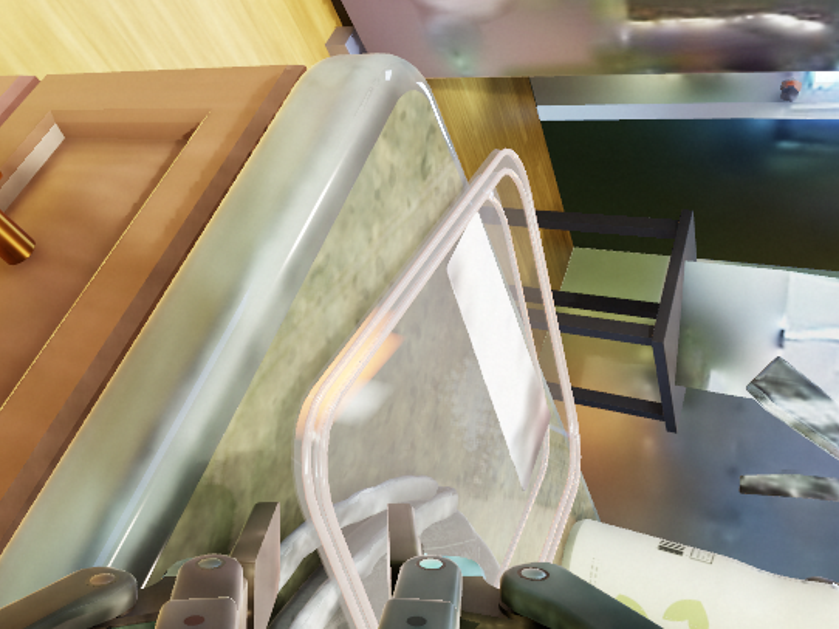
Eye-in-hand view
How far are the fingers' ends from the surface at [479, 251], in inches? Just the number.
4.9
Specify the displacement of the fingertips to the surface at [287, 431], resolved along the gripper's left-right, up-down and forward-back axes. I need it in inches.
0.5 left, 0.9 up, 0.5 forward
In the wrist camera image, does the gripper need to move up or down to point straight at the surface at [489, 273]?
up
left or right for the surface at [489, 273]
right
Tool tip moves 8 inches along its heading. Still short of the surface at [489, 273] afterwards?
no
